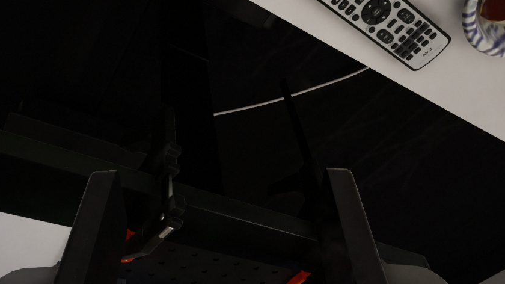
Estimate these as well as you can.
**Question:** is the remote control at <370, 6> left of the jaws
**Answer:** No

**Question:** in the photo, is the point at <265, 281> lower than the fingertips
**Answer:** Yes

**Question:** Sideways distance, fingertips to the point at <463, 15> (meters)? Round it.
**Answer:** right 0.24

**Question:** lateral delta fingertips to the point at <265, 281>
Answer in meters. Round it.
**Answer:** right 0.05

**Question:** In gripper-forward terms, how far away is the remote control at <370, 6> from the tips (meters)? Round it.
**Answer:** 0.35

